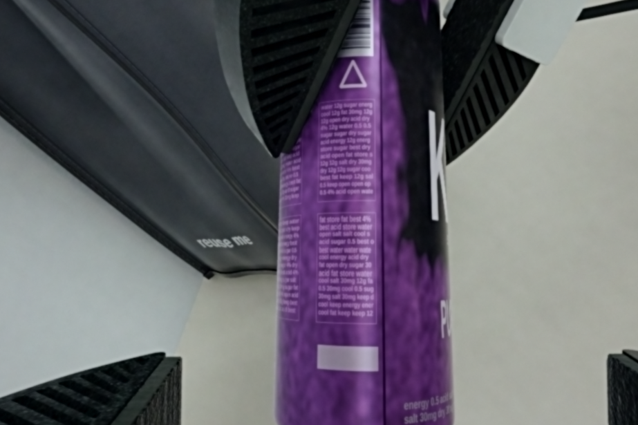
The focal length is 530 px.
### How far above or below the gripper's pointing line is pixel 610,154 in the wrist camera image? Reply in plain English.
From the hand camera's perspective, pixel 610,154 is offset from the gripper centerline by 6 centimeters up.

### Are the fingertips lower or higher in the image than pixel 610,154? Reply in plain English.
The fingertips are lower in the image.

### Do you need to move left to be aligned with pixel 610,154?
no

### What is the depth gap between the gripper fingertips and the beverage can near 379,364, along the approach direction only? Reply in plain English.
The forward offset of the beverage can near 379,364 from the gripper's fingertips along the approach axis is 2 centimeters.

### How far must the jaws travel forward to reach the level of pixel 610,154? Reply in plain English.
Only counting the approach direction, pixel 610,154 is forward of the fingertip plane by 32 centimeters.

